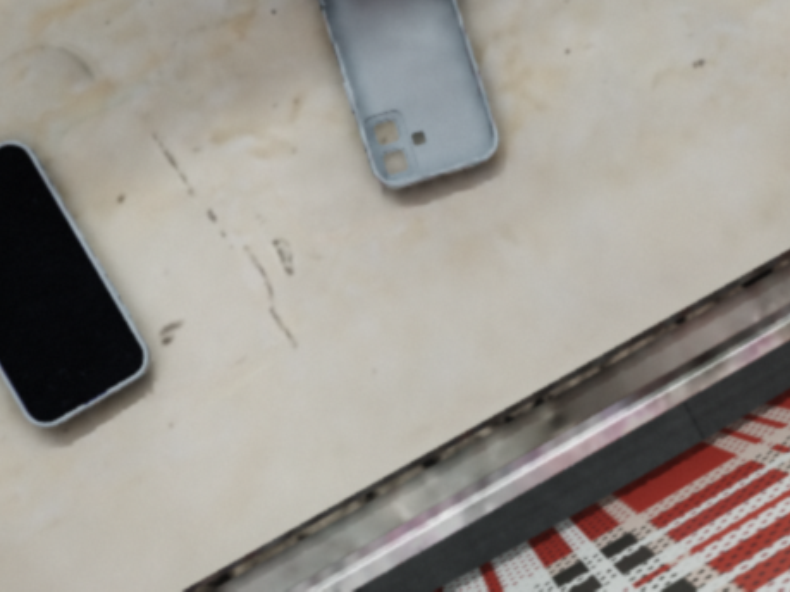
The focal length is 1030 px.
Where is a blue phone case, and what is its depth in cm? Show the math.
Pixel: (393, 26)
Edges: (339, 67), (464, 28)
Size in pixels = sqrt((464 - 339)**2 + (67 - 28)**2) = 131 px
Physical size ~ 7.6 cm
Distance from the camera = focal length * physical size / size in pixels = 1030 * 7.6 / 131 = 59.8 cm
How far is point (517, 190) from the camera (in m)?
0.590
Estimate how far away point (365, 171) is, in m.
0.585
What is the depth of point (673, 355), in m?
0.608
